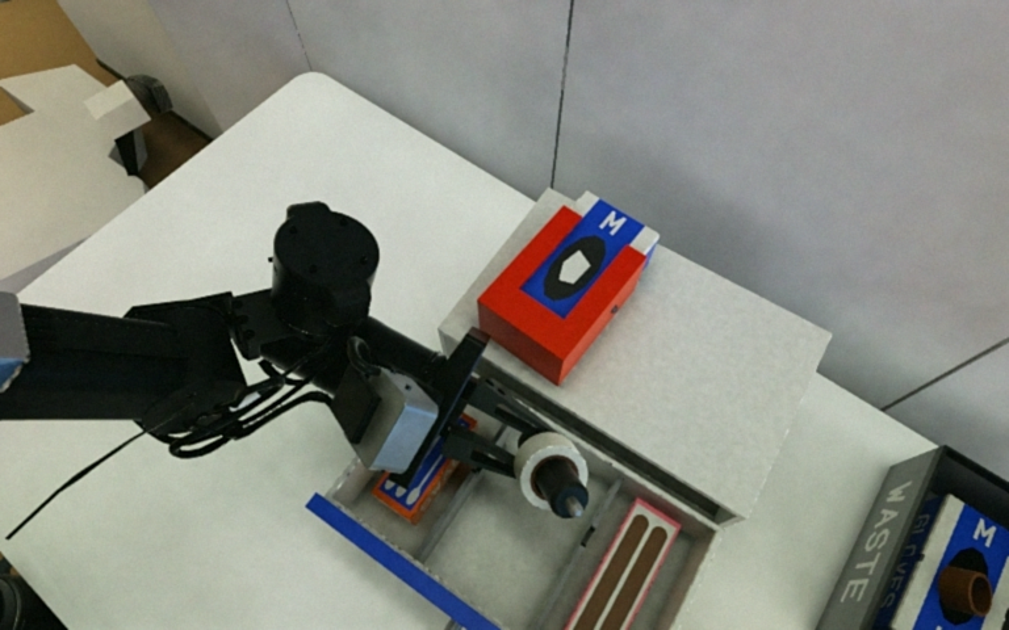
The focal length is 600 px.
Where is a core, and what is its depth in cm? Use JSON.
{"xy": [975, 589], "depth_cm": 47.8}
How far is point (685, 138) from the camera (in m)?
0.501
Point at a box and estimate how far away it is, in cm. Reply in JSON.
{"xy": [570, 276], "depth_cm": 44.0}
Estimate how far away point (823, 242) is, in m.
0.489
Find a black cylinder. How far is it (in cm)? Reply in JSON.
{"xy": [574, 500], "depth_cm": 34.7}
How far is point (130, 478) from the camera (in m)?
0.565
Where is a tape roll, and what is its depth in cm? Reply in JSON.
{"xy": [559, 446], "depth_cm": 37.8}
